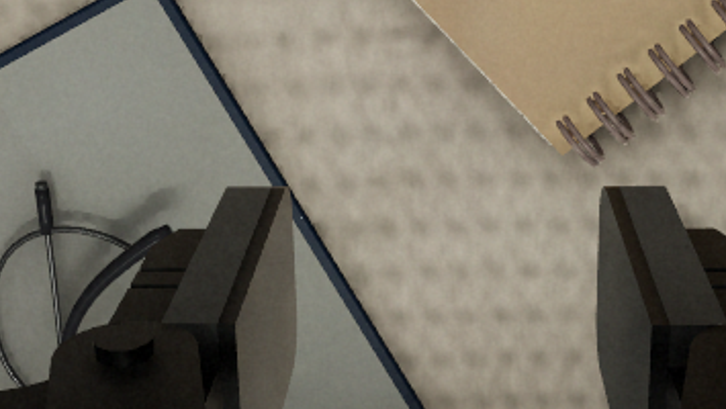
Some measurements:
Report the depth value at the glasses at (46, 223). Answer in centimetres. 32 cm.
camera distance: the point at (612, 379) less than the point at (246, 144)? Yes.
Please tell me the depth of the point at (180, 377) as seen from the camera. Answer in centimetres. 11 cm.
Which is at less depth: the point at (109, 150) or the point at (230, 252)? The point at (230, 252).
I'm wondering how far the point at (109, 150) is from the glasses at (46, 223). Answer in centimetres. 2 cm.
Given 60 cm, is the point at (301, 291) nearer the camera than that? Yes.
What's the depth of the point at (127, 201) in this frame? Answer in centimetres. 32 cm.
